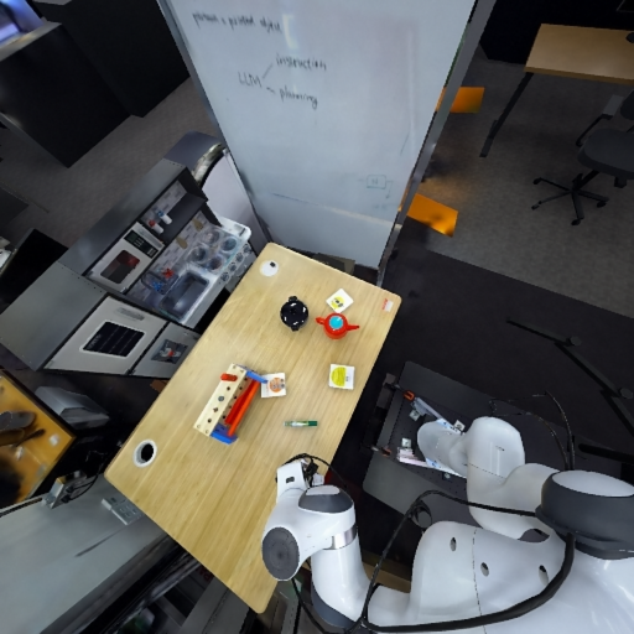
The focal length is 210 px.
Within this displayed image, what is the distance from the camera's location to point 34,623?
677 mm

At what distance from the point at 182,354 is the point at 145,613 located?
3.656 ft

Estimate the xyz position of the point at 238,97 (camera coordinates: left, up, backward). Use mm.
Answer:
(367, 1025, -971)

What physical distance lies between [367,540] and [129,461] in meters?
1.50

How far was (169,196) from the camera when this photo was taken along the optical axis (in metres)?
1.01

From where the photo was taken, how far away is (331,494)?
41.4 cm

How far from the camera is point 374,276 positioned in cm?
201.7

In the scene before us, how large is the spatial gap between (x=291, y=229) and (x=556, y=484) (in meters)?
1.80

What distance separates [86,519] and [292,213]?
2.06 m

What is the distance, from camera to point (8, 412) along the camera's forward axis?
107.8 centimetres

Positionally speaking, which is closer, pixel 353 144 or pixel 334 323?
pixel 334 323

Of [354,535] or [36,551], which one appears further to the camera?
[36,551]

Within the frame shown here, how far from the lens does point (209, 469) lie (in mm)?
789

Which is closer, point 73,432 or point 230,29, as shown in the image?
point 230,29

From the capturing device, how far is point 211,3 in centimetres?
73.4

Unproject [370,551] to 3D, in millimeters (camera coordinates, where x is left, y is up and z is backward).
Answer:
(-349, -1520, -1350)

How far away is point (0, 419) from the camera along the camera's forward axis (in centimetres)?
106.3
